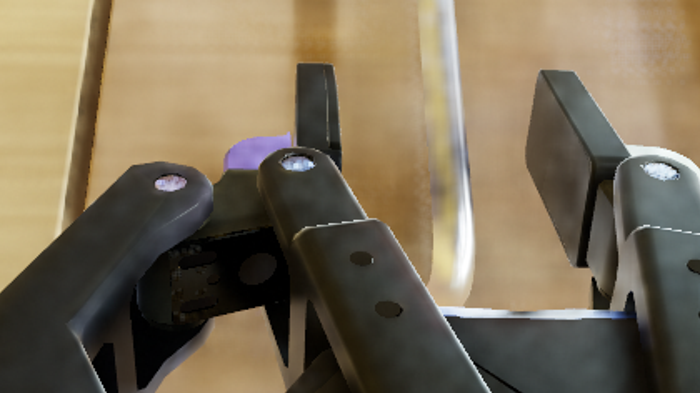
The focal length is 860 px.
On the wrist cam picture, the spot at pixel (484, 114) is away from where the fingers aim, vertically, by 1.5 cm down.
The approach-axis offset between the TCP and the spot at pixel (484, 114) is 2.6 cm.
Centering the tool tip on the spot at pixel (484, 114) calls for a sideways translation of 1.8 cm to the right.
